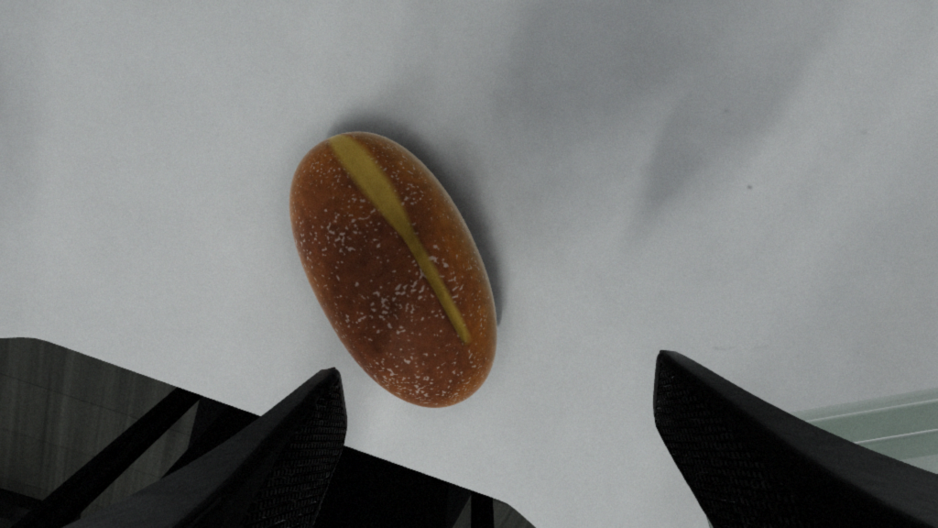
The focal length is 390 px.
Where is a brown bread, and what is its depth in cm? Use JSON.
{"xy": [385, 210], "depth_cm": 12.8}
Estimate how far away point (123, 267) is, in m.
0.18
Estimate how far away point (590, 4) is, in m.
0.15
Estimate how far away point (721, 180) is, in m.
0.17
